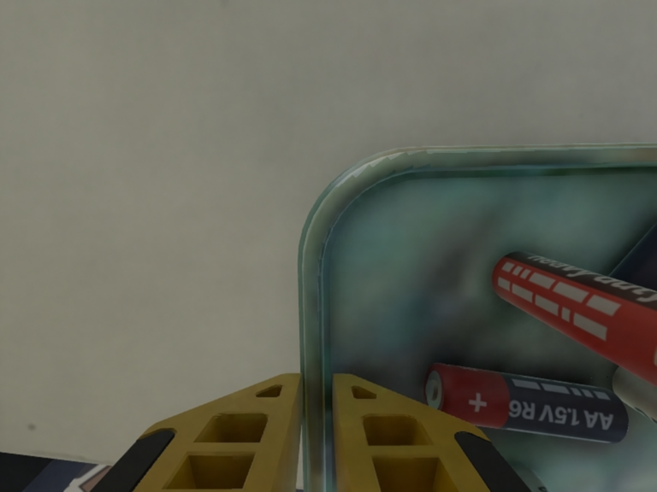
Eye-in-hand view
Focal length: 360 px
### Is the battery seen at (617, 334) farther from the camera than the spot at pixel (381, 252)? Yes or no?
No.

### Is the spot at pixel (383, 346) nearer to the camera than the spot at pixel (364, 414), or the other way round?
spot at pixel (364, 414)

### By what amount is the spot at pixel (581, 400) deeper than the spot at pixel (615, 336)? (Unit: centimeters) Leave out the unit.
3.3

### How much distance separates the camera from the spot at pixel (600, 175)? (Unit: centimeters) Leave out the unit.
9.1

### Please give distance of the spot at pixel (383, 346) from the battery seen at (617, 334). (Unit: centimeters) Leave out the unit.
5.1

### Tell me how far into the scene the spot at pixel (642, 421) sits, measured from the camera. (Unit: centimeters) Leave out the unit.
10.4

